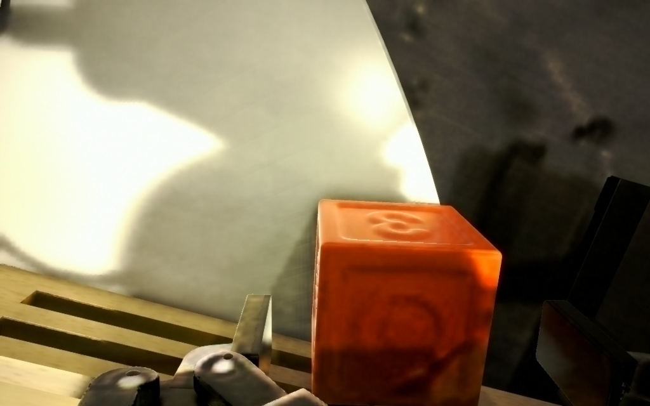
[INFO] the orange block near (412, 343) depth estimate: 0.146 m
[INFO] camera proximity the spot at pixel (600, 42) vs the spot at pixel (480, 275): the spot at pixel (480, 275)
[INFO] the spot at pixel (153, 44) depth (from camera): 0.173 m
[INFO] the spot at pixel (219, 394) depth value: 0.094 m
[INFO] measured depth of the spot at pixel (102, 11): 0.169 m
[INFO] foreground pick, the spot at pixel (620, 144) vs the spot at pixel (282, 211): the spot at pixel (282, 211)
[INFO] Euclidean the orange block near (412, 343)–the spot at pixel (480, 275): 0.029 m
